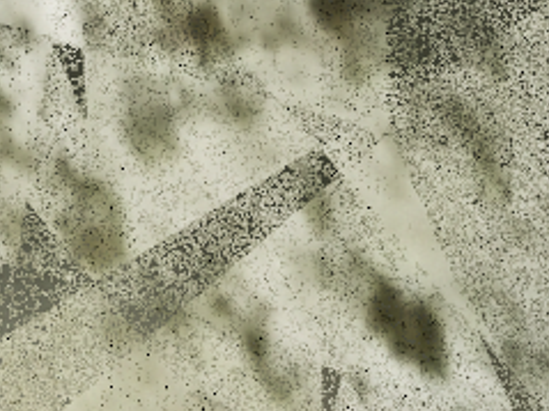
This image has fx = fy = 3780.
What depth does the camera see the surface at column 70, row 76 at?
236 mm
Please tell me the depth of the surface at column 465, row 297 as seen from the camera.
250 mm
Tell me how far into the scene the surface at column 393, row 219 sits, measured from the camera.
252 mm
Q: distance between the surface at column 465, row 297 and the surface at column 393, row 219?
7 mm
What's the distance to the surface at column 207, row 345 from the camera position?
267 mm
